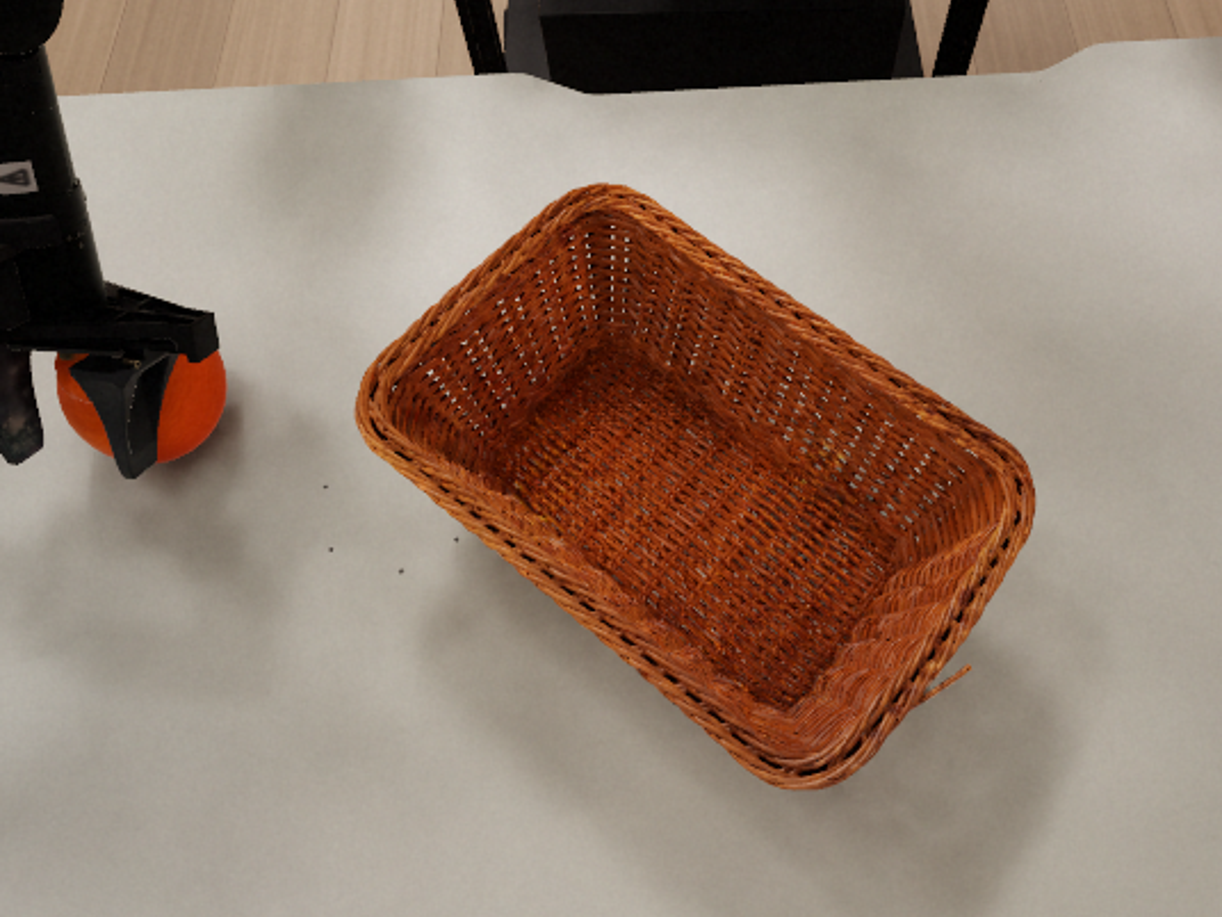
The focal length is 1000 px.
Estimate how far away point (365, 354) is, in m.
0.602
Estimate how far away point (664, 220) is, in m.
0.531
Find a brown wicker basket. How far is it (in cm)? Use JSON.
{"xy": [849, 690], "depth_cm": 46.3}
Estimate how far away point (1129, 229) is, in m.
0.653
